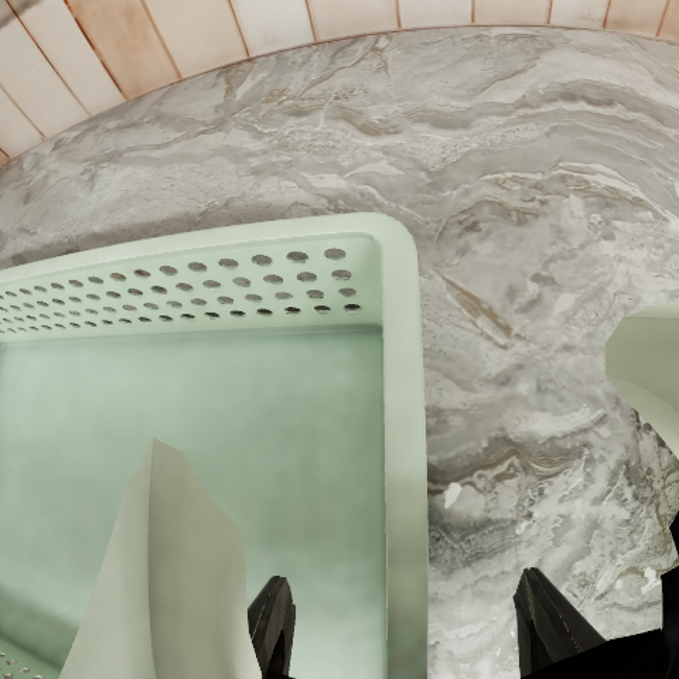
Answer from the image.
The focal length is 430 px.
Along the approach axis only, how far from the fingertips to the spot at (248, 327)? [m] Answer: around 0.138m
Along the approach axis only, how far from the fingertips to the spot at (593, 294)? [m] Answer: around 0.143m
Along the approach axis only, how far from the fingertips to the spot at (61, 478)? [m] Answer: around 0.088m
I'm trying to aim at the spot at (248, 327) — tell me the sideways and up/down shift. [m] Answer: 0.078m to the left, 0.021m up
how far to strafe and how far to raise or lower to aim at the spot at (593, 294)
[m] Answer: 0.110m to the right, 0.039m up
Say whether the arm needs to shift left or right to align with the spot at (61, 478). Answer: left
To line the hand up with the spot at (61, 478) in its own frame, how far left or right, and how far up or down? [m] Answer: 0.210m to the left, 0.060m down
